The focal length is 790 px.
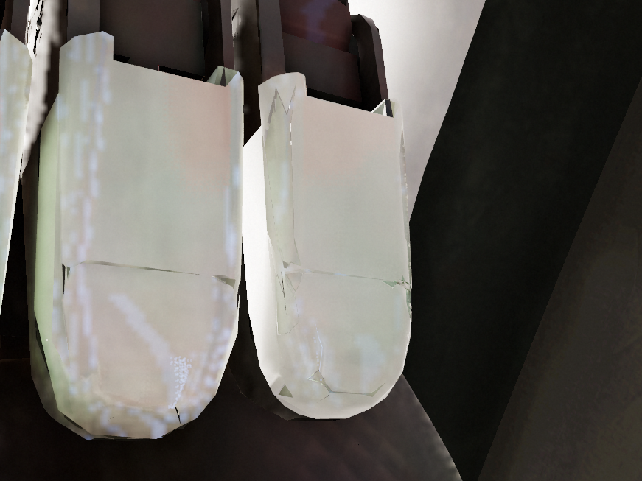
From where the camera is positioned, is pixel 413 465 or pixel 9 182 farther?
pixel 413 465

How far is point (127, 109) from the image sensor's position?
2.54 inches

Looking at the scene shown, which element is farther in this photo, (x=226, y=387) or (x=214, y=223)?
(x=226, y=387)

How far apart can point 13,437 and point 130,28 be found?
45 millimetres

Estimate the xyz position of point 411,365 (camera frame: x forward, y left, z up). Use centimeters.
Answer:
(125.1, -14.4, -19.9)

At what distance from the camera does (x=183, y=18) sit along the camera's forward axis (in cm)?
7.9

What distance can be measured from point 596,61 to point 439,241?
1.127 ft

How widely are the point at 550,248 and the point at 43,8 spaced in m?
1.223

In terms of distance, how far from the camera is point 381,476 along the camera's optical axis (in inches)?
3.97

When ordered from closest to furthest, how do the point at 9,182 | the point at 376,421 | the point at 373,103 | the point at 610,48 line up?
the point at 9,182 < the point at 373,103 < the point at 376,421 < the point at 610,48

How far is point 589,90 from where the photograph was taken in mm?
1153

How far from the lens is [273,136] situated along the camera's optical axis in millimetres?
75

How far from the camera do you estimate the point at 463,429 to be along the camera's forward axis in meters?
1.327

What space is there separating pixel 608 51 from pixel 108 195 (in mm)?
1190

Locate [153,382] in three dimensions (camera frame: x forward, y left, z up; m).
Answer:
(0.059, 0.012, -0.011)

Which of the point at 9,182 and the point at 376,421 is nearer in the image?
the point at 9,182

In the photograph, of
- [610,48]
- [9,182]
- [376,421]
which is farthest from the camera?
[610,48]

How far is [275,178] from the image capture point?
0.242ft

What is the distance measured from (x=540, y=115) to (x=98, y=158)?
3.786ft

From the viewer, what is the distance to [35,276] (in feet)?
0.208

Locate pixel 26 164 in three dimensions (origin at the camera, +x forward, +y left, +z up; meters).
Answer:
(0.073, 0.027, 0.007)

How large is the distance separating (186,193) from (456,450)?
4.421 ft

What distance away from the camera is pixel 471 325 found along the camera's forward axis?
1.256 meters
